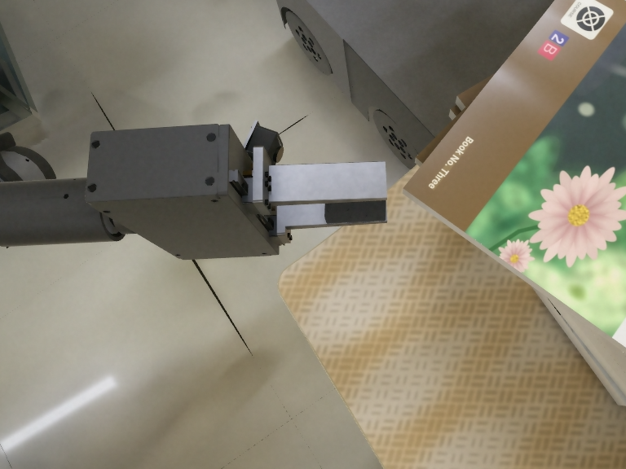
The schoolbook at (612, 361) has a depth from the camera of 46.9 centimeters.
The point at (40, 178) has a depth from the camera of 47.7 centimeters.
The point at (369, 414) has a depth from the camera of 53.6 centimeters.
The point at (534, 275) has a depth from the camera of 35.4 centimeters.
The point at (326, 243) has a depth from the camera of 58.3 centimeters.
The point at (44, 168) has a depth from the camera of 48.6 centimeters.
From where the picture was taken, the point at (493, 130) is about 38.2 centimeters away.
